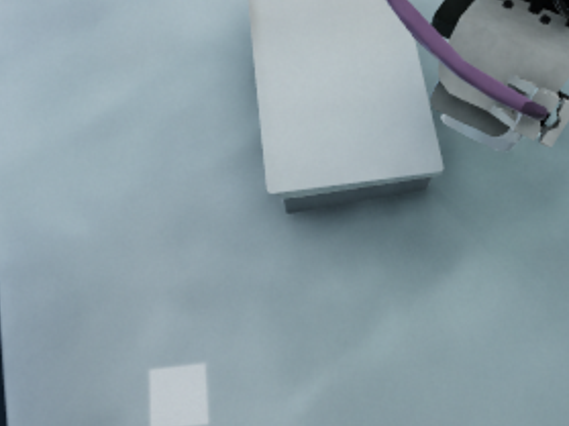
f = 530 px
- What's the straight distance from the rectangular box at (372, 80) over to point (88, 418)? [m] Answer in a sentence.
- distance from the rectangular box at (372, 80) to point (88, 418) is roughly 0.376m
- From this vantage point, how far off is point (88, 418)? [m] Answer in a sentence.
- The camera's distance to point (88, 418) comes out to 0.449m.
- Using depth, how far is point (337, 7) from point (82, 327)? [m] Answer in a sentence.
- Taking depth into account, point (337, 7) and point (82, 327) are 0.370m apart.
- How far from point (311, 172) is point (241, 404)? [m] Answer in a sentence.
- As the crow flies, point (241, 404) to point (311, 172) is 0.202m.
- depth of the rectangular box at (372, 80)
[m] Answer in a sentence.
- Seen from the camera, the rectangular box at (372, 80) lies at a depth of 0.450m.
